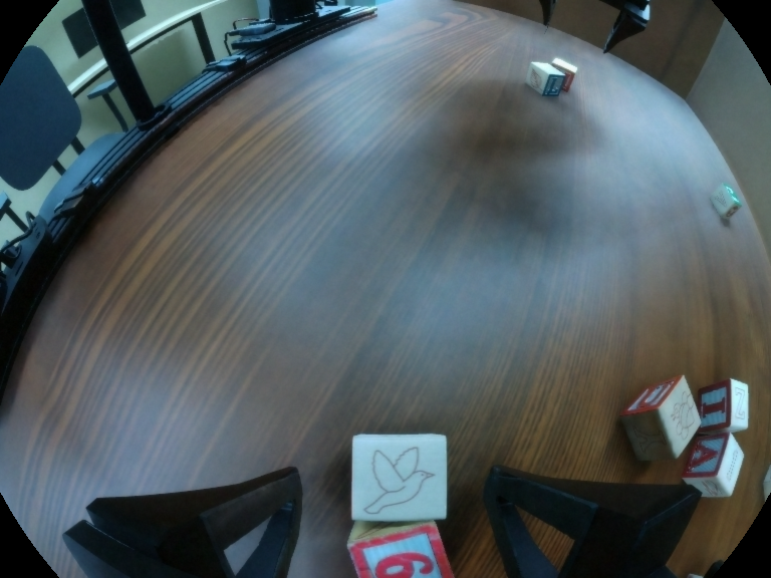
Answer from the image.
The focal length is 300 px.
- the block at <712, 198> side-to-side offset from the gripper axis: right by 389 millimeters
- the spot at <240, 160> side-to-side offset from the gripper axis: left by 112 millimeters
- the spot at <302, 432> side-to-side offset from the gripper axis: left by 39 millimeters
- the spot at <434, 296> side-to-side offset from the gripper axis: right by 20 millimeters
- forward distance from the fingertips along the gripper's axis to the block at <712, 198>: 91 millimeters
